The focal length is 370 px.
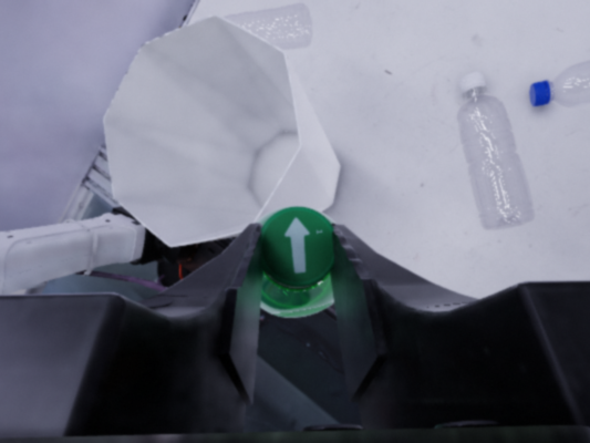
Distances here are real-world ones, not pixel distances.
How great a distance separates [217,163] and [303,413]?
422mm

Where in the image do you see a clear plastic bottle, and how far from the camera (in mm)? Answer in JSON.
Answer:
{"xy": [496, 199], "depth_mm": 469}

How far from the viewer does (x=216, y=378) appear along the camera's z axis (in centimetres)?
7.2

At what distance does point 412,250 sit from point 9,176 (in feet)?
2.274

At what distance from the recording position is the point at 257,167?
25.50 inches

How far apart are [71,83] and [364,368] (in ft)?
2.445

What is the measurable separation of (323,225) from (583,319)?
10.4 centimetres

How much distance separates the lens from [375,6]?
23.40 inches

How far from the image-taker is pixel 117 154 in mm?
400

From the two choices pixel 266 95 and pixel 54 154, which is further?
pixel 54 154

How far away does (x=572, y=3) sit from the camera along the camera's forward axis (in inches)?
19.88

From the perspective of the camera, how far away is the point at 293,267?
13.2 cm

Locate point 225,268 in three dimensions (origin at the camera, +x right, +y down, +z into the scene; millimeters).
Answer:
(-18, 12, 94)

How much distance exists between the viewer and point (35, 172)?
0.689 meters

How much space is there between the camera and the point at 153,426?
0.131ft

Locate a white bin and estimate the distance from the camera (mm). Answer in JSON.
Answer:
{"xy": [176, 131], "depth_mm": 480}

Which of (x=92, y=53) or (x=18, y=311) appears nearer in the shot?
(x=18, y=311)

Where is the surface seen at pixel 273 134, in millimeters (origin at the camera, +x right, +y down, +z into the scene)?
(-35, -147, 628)
